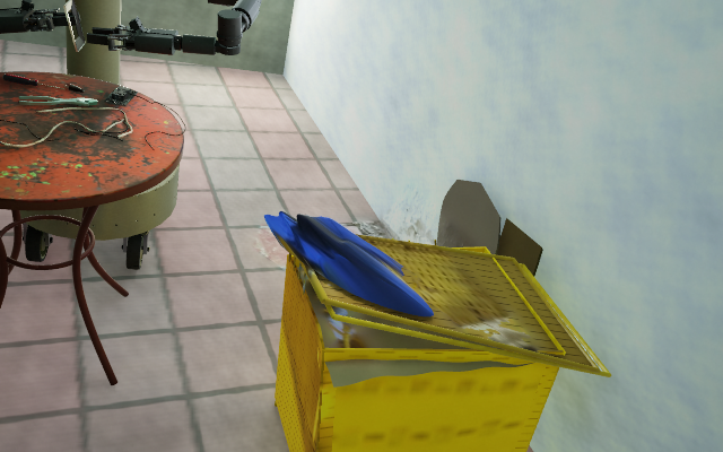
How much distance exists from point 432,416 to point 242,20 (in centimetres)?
113.0

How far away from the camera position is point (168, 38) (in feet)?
5.683

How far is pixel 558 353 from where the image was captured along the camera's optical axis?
5.503 feet

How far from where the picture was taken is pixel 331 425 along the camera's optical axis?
161.4 centimetres

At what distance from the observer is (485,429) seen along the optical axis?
1756 millimetres

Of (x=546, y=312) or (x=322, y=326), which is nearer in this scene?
(x=322, y=326)

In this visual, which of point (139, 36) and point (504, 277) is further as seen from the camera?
point (504, 277)

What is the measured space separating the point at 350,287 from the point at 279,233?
0.714 ft

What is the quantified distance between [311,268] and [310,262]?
0.014 meters

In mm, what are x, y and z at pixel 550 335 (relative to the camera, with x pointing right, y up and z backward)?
(477, -275, -1726)

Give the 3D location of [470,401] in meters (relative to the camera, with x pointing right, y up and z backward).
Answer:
(0.268, -0.431, -1.683)

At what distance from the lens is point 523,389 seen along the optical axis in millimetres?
1716

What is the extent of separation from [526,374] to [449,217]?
34.45 inches

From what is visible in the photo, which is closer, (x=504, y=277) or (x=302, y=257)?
(x=302, y=257)

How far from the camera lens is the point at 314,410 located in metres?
1.617

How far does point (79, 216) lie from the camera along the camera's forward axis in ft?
7.197

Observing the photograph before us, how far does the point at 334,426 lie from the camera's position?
1.618 metres

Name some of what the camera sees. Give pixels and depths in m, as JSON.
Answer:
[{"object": "dark grey switch", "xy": [123, 96], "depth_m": 1.927}, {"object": "slip joint pliers", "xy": [77, 101], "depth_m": 1.857}, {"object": "blue cloth", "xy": [364, 270], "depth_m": 1.618}, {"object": "yellow hamper lid", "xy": [473, 289], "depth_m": 1.799}]
